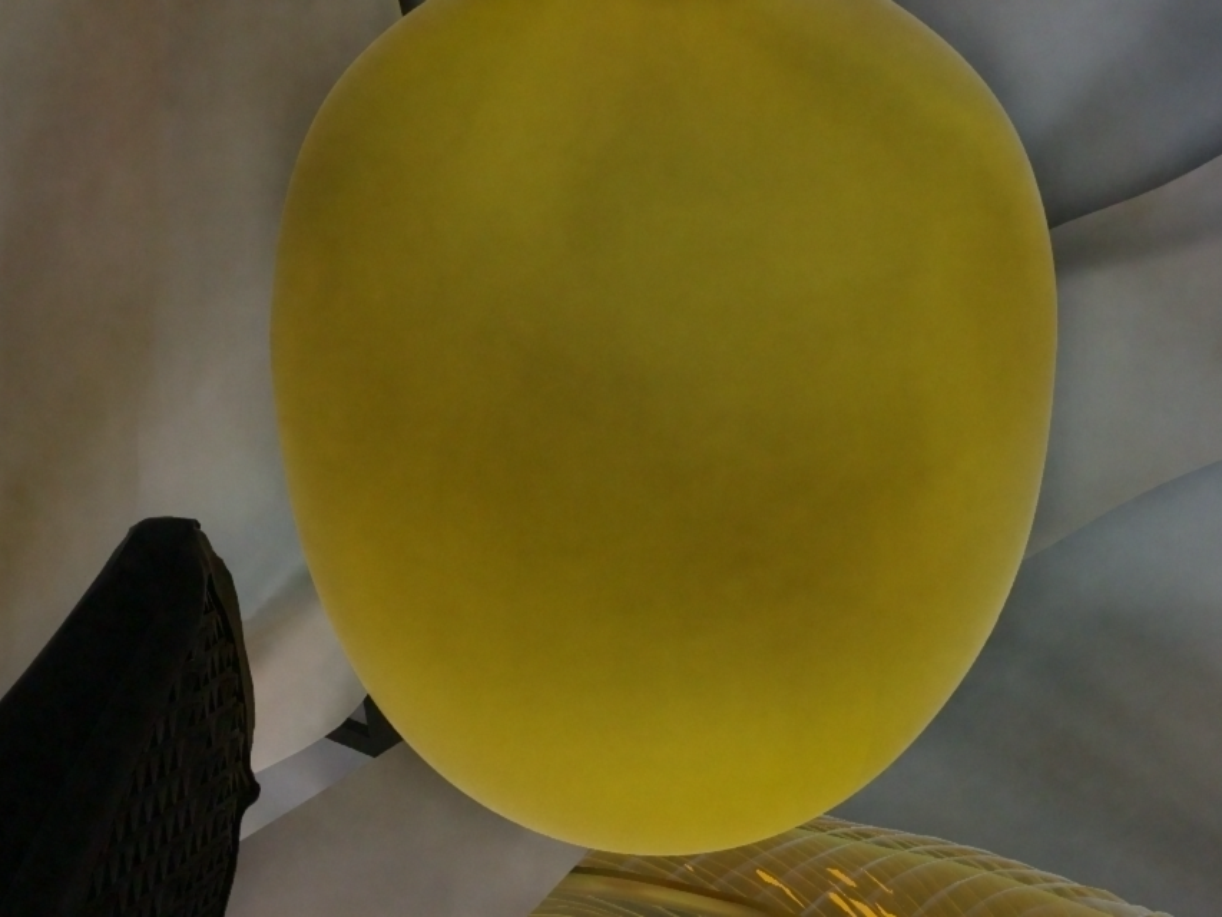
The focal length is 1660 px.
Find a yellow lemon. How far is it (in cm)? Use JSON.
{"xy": [664, 549], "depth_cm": 11.0}
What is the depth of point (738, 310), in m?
0.106
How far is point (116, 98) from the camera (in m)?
0.127
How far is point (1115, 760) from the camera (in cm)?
19.2
